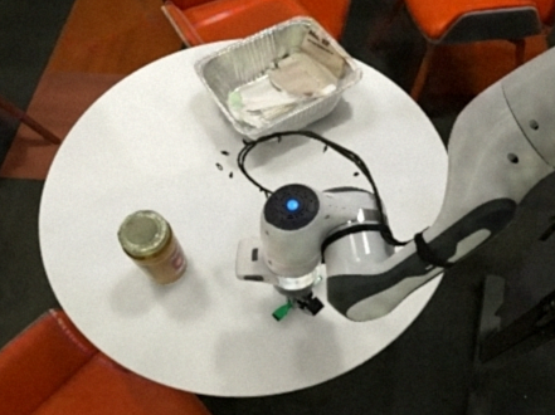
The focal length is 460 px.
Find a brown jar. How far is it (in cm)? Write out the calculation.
Pixel: (169, 272)
Edges: (139, 270), (182, 246)
Span in pixels = sqrt((182 - 139)^2 + (270 - 246)^2) = 49 px
Actual span: about 8.6 cm
Distance = focal length * actual span / span in pixels = 460 * 8.6 / 49 = 80.7 cm
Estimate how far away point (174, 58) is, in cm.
117.8
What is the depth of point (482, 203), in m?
0.464
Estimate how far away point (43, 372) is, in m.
1.040
